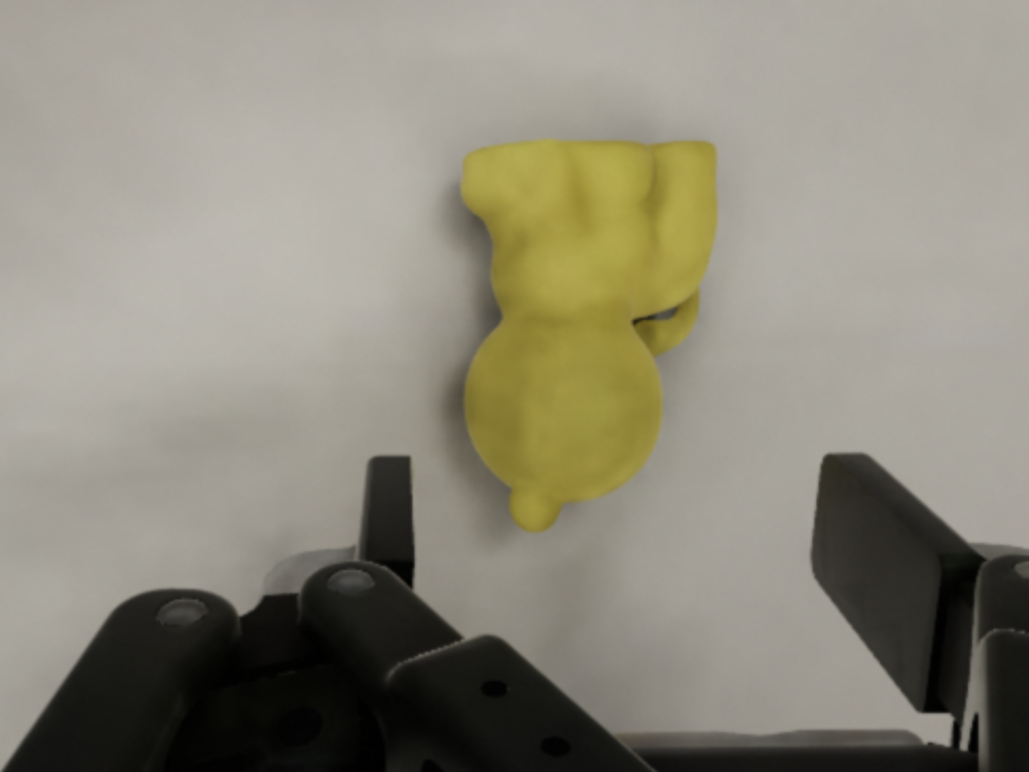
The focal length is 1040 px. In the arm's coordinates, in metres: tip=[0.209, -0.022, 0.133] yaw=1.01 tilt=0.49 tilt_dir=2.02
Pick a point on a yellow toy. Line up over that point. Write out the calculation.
Yellow toy: at (653, 226)
Going straight down, the gripper lands at: (455, 483)
Error right in the picture: about 0.038 m
Error up in the picture: about 0.058 m
Picture right, in the arm's axes = (cos(yaw), sin(yaw)) = (cos(1.01), sin(1.01)) = (0.532, 0.847)
Picture up, in the arm's axes = (-sin(yaw), cos(yaw)) = (-0.847, 0.532)
Move = error right * picture right + error up * picture up = 0.038 * (0.532, 0.847) + 0.058 * (-0.847, 0.532) = (-0.029, 0.063) m
Goal = tip + move = (0.209, -0.022) + (-0.029, 0.063) = (0.180, 0.041) m
Length of the move = sqrt((-0.029)^2 + 0.063^2) = 0.069 m
Lined up before the move (within 0.02 m)? 0.069 >= 0.02, so no
